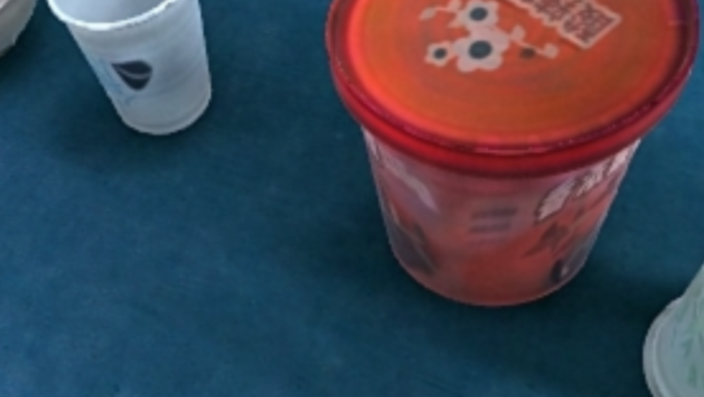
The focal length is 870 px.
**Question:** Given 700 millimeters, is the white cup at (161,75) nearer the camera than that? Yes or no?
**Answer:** Yes

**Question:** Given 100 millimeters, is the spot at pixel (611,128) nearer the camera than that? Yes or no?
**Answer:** No

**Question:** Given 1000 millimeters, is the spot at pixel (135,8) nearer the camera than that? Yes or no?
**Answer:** Yes

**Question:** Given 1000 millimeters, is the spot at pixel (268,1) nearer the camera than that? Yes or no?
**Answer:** Yes

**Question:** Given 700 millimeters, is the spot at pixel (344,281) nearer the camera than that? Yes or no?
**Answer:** Yes

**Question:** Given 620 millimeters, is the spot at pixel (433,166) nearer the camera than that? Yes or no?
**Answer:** Yes

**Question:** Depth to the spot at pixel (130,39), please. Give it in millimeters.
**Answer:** 395 millimeters

